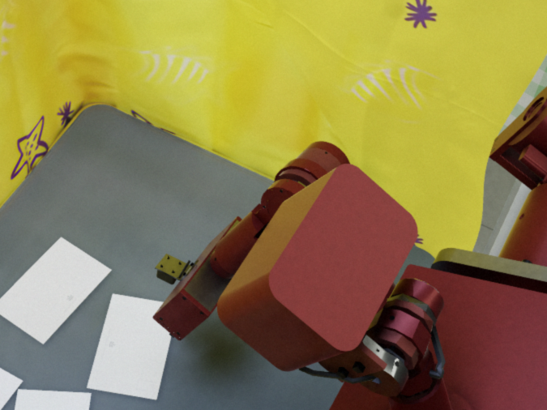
From where the picture was taken, the white postcard at <141, 344> is about 1338 mm away.
From where the picture was taken, the spot at <382, 269> is about 603 mm away.
From where the picture was taken, the spot at <234, 314> is about 603 mm away.
From where the picture was taken, the spot at <415, 274> is about 818 mm away.
From where the picture was taken, the spot at <409, 362> is about 622 mm away.
From where the picture was taken, the spot at <91, 303> is about 1371 mm away.
The 3D distance between the spot at <523, 147> and the white postcard at <141, 344> comes to 613 mm.
In this image, the depth of the spot at <523, 147> is roughly 956 mm.
